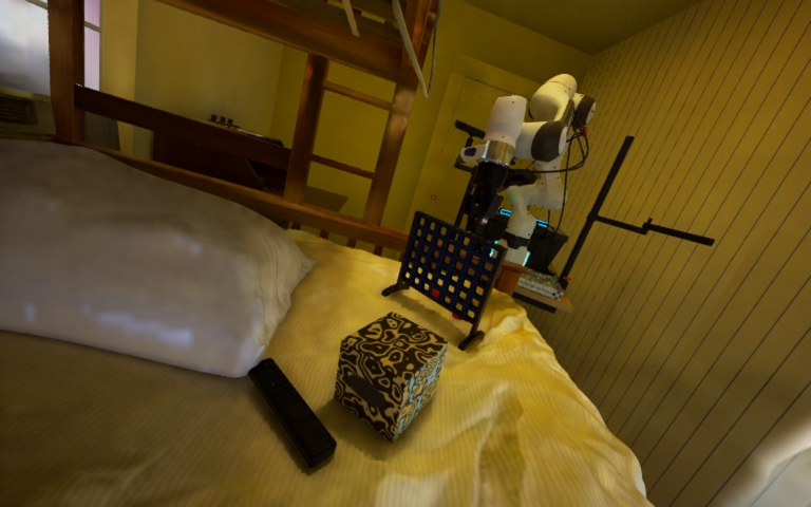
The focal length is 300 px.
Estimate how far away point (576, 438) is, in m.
0.464
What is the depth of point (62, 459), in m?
0.285
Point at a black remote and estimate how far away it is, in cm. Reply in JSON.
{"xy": [296, 426], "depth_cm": 36.2}
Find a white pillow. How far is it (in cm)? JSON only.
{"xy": [134, 278], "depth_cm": 41.3}
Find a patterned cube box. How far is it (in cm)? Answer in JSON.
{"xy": [377, 369], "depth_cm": 39.6}
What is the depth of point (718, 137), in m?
1.502
